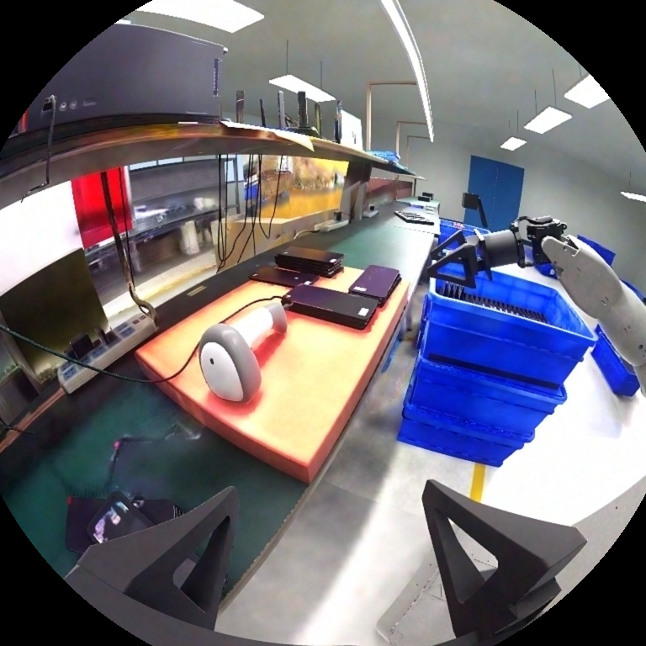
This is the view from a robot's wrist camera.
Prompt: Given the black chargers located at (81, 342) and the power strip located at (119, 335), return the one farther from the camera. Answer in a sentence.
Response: The power strip, it's more distant.

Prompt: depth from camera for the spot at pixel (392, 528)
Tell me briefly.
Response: 28.2 in, roughly.

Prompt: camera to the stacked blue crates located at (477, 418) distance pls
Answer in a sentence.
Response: It's about 31.8 in away.

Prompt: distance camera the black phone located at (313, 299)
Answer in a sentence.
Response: The depth is 17.7 in.

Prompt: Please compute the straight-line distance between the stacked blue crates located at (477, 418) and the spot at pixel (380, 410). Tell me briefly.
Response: Looks like 20.7 in.

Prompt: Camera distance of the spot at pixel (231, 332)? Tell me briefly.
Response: 9.9 in or so.

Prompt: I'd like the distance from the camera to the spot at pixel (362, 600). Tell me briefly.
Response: Around 18.6 in.

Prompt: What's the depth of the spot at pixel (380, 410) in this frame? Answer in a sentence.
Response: I'd say 48.3 in.

